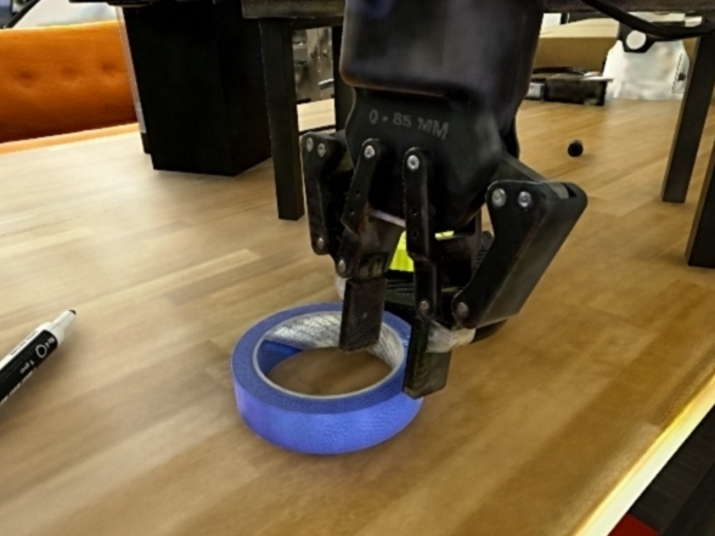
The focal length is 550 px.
Relative to the camera, point column 628, row 518 sits at a depth of 107.9 cm.
From the white marker at pixel column 27, row 359 to the blue tape roll at pixel column 277, row 410 it is 16.4 cm.
In this photo, of the white marker at pixel column 27, row 359 and point column 0, row 287, the one closer to the camera is the white marker at pixel column 27, row 359.
From point column 668, row 317 to point column 242, row 429 it is 28.2 cm.
In this image, the depth of the blue tape roll at pixel column 277, row 410 is roughly 25.4 cm.
Seen from the camera, point column 668, row 317 lies at a depth of 36.4 cm.
